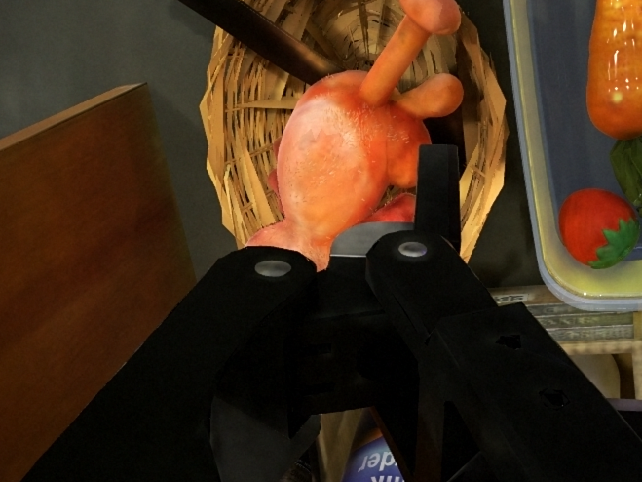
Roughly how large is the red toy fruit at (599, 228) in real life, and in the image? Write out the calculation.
Physical span ~ 4.7 cm
Edge pixels: (560, 209), (634, 246)
Span in pixels = sqrt((634 - 560)**2 + (246 - 209)**2) = 83 px
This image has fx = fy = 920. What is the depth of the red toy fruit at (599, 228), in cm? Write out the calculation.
Distance = focal length * physical span / span in pixels = 920 * 4.7 / 83 = 52.1 cm
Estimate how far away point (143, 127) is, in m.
0.591
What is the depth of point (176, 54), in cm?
58.8
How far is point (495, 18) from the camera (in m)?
0.530
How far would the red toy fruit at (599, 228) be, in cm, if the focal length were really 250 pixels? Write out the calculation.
Distance = focal length * physical span / span in pixels = 250 * 4.7 / 83 = 14.2 cm
